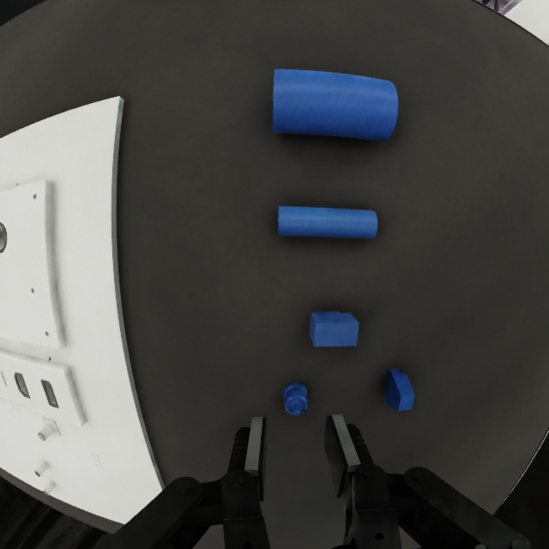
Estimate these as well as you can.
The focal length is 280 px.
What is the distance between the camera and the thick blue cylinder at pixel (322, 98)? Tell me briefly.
Somewhere near 10.6 cm.
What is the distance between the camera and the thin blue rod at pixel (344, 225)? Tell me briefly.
Somewhere near 13.2 cm.
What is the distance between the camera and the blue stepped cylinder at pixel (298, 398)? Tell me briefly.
Somewhere near 14.9 cm.
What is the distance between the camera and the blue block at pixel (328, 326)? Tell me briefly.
Somewhere near 12.8 cm.
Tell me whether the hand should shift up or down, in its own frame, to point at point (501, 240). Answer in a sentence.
It's up.
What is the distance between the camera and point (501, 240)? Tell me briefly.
Somewhere near 14.7 cm.
